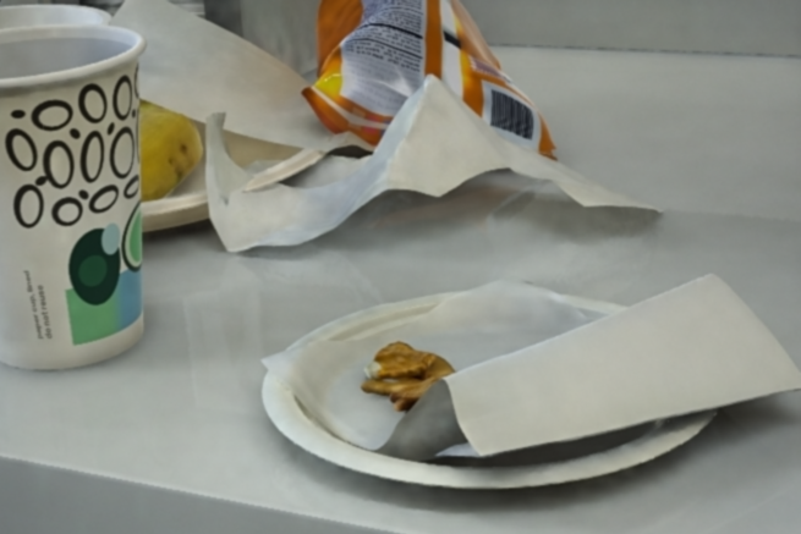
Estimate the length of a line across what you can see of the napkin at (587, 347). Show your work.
True size ≈ 14.8 cm
Endpoints: (307, 408), (753, 312)
Size in pixels = √((753 − 307)² + (408 − 312)²) = 456 px
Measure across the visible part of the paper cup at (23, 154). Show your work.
True size ≈ 13.4 cm
Endpoints: (23, 26), (23, 367)
Size in pixels = 367 − 26 = 341 px
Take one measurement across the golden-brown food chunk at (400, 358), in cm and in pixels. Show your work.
True size ≈ 2.2 cm
Endpoints: (370, 361), (435, 356)
Size in pixels = √((435 − 370)² + (361 − 356)²) = 65 px
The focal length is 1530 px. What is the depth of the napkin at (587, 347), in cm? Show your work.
Depth = focal length × true size ÷ size in pixels = 1530 × 14.8 ÷ 456 = 49.7 cm
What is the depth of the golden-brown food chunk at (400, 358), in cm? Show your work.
Depth = focal length × true size ÷ size in pixels = 1530 × 2.2 ÷ 65 = 51.8 cm
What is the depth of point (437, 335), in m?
0.561
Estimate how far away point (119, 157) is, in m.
0.551
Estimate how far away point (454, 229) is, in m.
0.685
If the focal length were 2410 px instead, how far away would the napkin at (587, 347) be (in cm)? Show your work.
Depth = focal length × true size ÷ size in pixels = 2410 × 14.8 ÷ 456 = 78.2 cm
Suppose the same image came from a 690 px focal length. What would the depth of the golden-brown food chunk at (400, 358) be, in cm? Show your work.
Depth = focal length × true size ÷ size in pixels = 690 × 2.2 ÷ 65 = 23.4 cm
